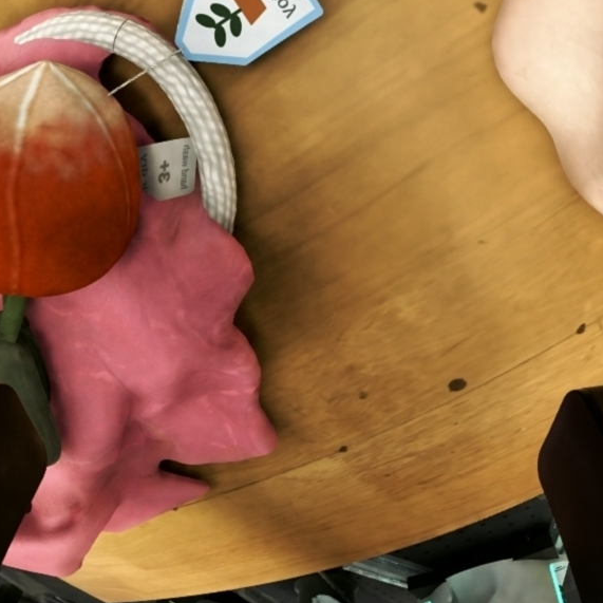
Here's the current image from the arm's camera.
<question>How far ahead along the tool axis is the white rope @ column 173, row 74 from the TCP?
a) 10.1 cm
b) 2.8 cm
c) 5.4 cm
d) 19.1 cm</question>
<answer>a) 10.1 cm</answer>
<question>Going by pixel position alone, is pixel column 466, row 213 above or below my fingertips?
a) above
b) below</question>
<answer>a) above</answer>
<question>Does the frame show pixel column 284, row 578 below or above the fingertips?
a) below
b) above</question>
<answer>a) below</answer>
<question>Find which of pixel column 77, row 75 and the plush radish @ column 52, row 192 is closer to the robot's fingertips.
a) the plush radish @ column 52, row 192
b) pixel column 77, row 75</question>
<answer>a) the plush radish @ column 52, row 192</answer>
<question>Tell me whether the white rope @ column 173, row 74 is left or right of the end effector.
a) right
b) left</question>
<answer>b) left</answer>
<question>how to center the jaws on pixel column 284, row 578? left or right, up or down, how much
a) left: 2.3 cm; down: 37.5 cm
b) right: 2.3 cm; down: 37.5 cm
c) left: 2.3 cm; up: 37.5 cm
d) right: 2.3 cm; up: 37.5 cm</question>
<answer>a) left: 2.3 cm; down: 37.5 cm</answer>
